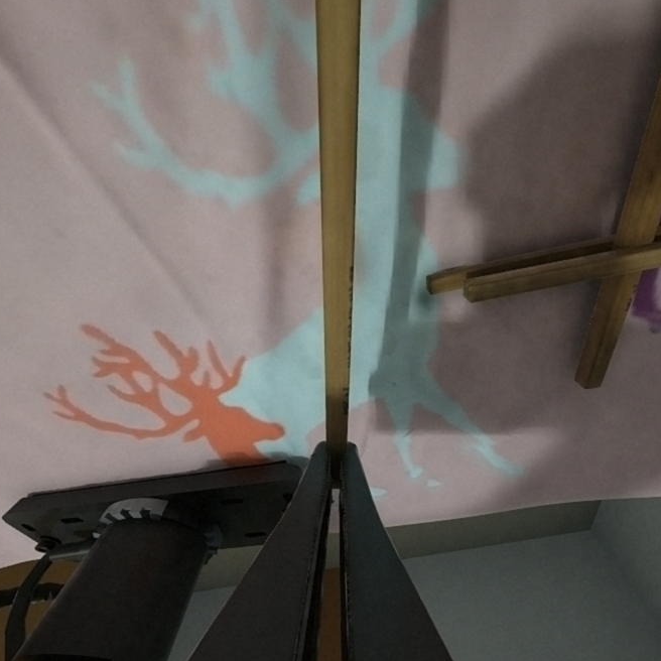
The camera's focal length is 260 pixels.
dist the long thin wooden stick @ (340, 117) to pixel (550, 480) (mm): 229
the long thin wooden stick @ (340, 117) camera depth (mm): 44
camera depth of pixel (200, 418) (mm): 144
